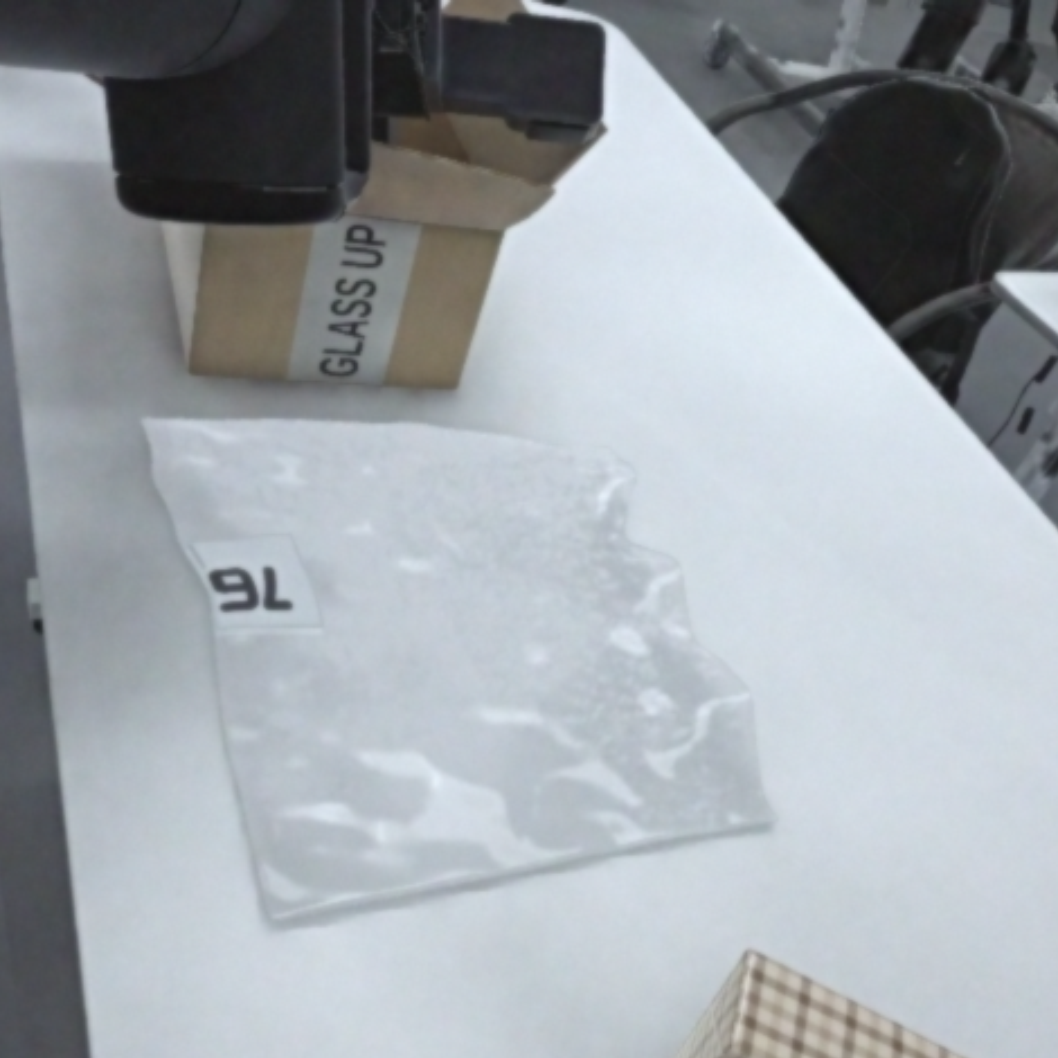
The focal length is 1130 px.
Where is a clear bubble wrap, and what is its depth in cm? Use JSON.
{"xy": [415, 696], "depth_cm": 46.2}
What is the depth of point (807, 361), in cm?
80.3
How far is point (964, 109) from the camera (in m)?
1.578
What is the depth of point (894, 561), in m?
0.660
